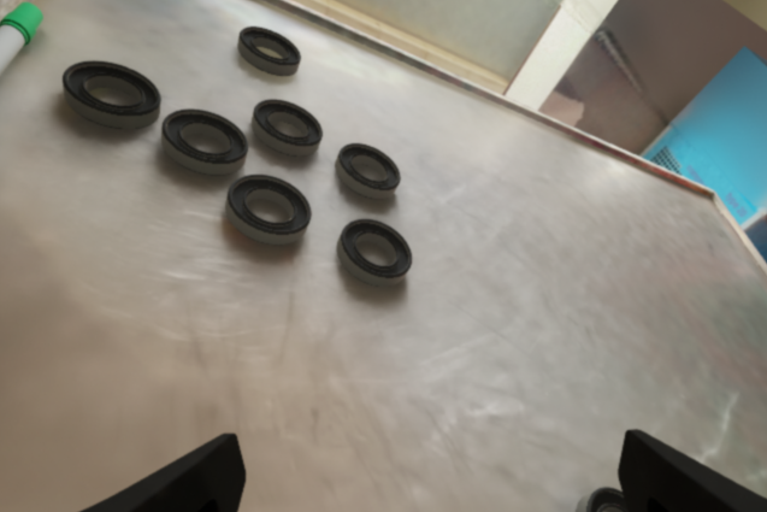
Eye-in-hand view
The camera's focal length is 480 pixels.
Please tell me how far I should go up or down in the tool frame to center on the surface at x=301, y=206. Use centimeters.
It's 3.0 centimeters down.
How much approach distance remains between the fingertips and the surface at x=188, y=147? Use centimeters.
About 35.6 centimeters.
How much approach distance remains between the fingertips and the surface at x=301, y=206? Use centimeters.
About 36.0 centimeters.
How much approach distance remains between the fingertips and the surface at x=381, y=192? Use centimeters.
About 43.5 centimeters.
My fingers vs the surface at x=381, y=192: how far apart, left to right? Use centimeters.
It comes to 5.3 centimeters left.
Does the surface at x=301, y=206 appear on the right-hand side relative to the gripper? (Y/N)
N
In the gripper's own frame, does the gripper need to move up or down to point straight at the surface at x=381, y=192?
It's down in the gripper's frame.
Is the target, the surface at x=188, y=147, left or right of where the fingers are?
Left, no doubt.
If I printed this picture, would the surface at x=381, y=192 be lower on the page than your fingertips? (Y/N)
N.
